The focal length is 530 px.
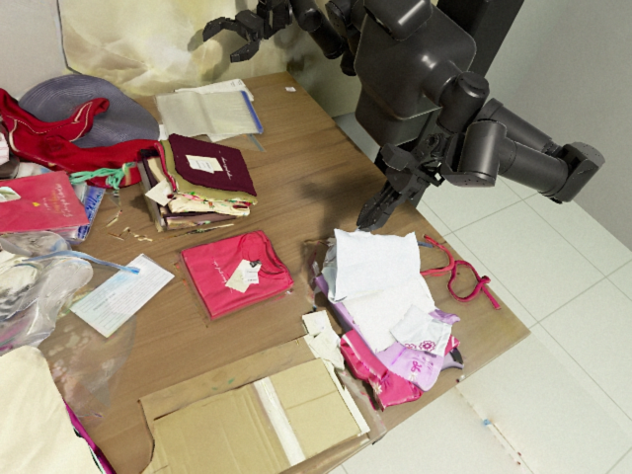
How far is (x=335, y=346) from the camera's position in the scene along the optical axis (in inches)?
47.51

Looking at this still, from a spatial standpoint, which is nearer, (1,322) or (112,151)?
(1,322)

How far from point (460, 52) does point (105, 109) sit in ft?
3.265

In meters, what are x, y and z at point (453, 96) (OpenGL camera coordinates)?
(0.329, 0.336, -1.255)

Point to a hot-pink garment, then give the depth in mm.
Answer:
[403,391], 1130 mm

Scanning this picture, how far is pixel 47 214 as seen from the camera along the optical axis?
1.220 metres

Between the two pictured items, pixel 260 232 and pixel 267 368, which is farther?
pixel 260 232

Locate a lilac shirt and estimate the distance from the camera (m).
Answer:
[424, 368], 1.151 m

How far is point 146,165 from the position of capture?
52.86 inches

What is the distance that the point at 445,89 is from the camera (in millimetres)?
1273

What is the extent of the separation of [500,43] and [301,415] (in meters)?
1.154

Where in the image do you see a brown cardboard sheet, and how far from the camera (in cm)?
(165, 400), 105.5 cm

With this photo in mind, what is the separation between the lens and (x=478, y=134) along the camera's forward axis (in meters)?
1.028

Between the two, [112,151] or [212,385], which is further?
[112,151]

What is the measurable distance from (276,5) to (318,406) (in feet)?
3.616

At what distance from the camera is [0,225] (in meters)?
1.143

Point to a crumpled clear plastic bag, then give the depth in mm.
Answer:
(76, 335), 1066 mm

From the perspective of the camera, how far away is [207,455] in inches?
39.31

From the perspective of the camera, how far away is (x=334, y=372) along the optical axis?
1.169 meters

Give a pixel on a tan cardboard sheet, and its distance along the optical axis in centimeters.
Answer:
(250, 428), 105.1 centimeters

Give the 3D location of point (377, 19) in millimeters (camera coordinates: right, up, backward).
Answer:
(147, 520, -1256)

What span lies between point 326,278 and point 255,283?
0.170 m

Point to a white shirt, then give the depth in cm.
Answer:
[392,326], 122.5 cm
